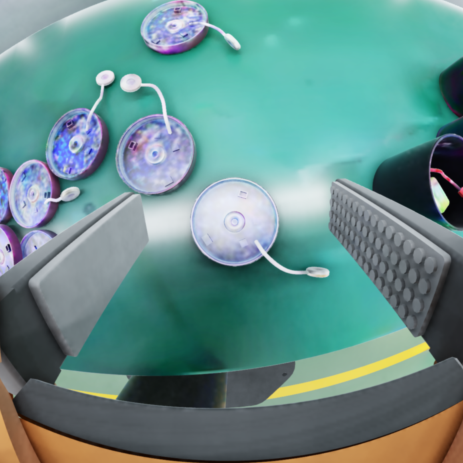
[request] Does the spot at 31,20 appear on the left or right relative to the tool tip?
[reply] The spot at 31,20 lies to the gripper's left.
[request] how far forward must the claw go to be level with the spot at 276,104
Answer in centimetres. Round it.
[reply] The along-axis distance from the fingertips to the spot at 276,104 works out to 10 cm.
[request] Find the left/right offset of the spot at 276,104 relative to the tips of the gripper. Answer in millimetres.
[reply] The side-to-side move that centers the gripper on the spot at 276,104 is 33 mm to the right.
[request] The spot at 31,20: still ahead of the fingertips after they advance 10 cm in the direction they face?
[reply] yes
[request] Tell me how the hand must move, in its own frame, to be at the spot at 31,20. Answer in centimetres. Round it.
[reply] The hand-frame displacement from the fingertips to the spot at 31,20 is 28 cm to the left, 21 cm up and 18 cm forward.
